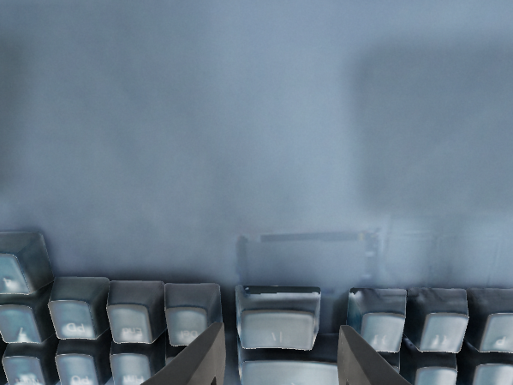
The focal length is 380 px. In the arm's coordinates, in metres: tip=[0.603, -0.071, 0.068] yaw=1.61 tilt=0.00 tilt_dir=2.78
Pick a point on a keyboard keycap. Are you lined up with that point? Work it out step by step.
Keyboard keycap: pixel (256, 328)
Where the gripper would land: (281, 324)
Gap right in the image ≈ -0.008 m
Gap up in the image ≈ -0.002 m
Image right, in the arm's axes = (cos(yaw), sin(yaw)) = (cos(1.61), sin(1.61)) = (-0.039, 0.999)
Image up, in the arm's axes = (-sin(yaw), cos(yaw)) = (-0.999, -0.039)
Move = gap right × image right + gap up × image up = -0.008 × (-0.039, 0.999) + (-0.002) × (-0.999, -0.039) = (0.002, -0.008) m
Goal = tip + move = (0.603, -0.071) + (0.002, -0.008) = (0.605, -0.079) m
Length of the move = √(0.002² + (-0.008)²) = 0.008 m
Lined up (within 0.02 m)? 0.008 < 0.02, so yes
